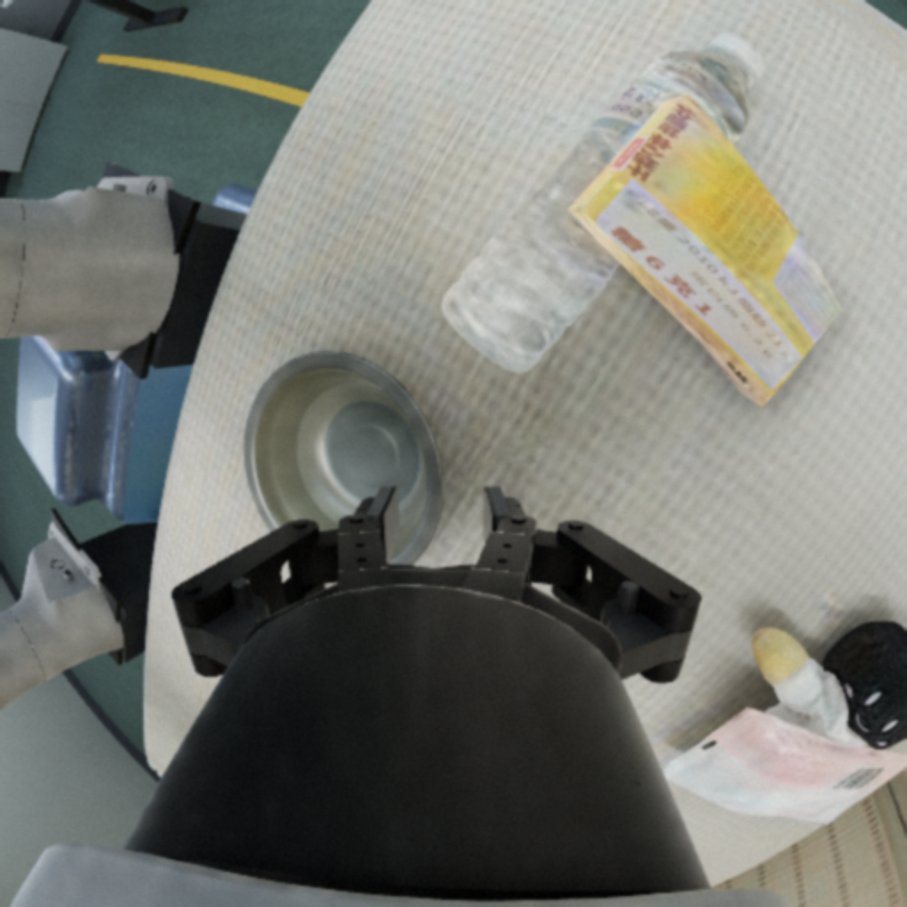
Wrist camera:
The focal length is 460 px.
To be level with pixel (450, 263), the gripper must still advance 91 mm.
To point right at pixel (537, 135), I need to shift 53 mm right and 193 mm up.
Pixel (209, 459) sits 350 mm from the camera.
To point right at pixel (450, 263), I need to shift 4 mm right and 116 mm up.
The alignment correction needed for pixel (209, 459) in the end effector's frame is 199 mm left and 20 mm down.
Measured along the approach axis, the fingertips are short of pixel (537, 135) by 74 mm.
